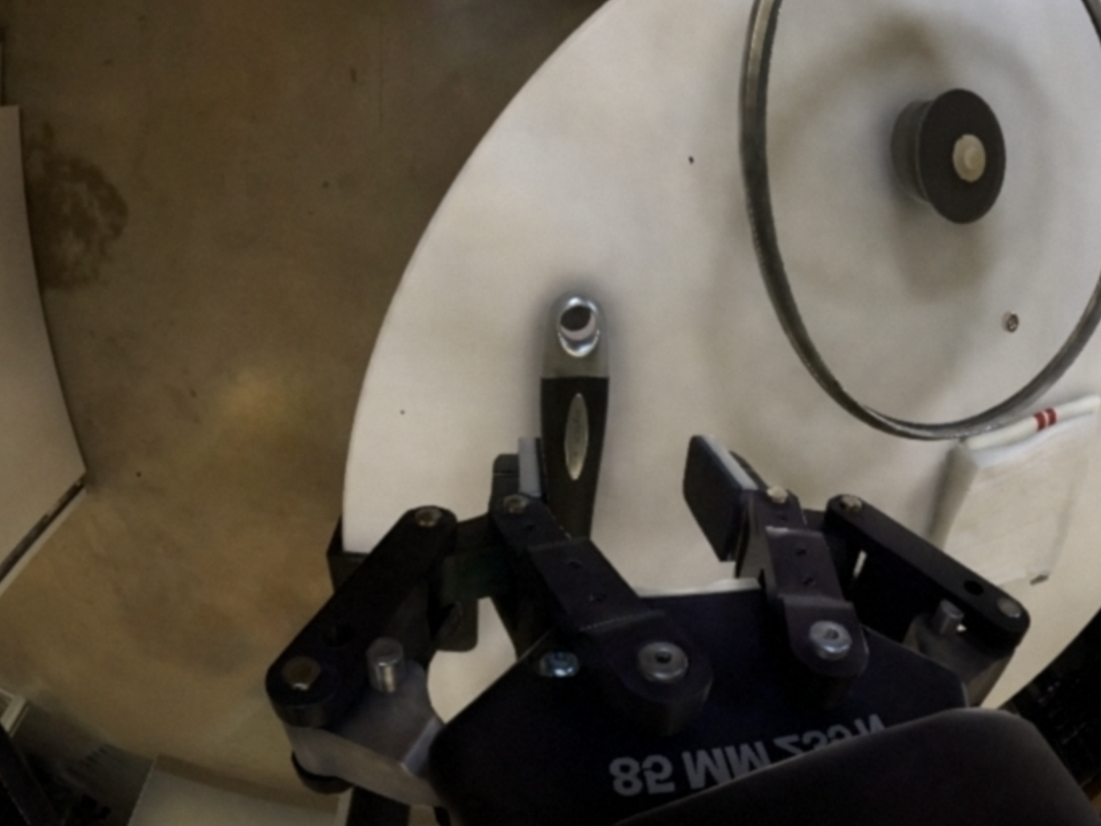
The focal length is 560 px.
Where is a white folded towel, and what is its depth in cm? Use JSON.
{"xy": [1029, 490], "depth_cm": 24.9}
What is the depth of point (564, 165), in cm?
20.8
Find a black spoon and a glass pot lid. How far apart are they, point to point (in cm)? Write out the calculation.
Black spoon: pixel (565, 438), depth ≈ 23.0 cm
Glass pot lid: pixel (990, 169), depth ≈ 16.2 cm
Gap across the image ≈ 21.9 cm
Depth gap = 23.0 - 16.2 = 6.8 cm
Straight-line distance = sqrt(gap across the image^2 + depth gap^2) = sqrt(21.9^2 + 6.8^2) = 22.9 cm
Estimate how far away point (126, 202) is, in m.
0.907
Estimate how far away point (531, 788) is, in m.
0.054
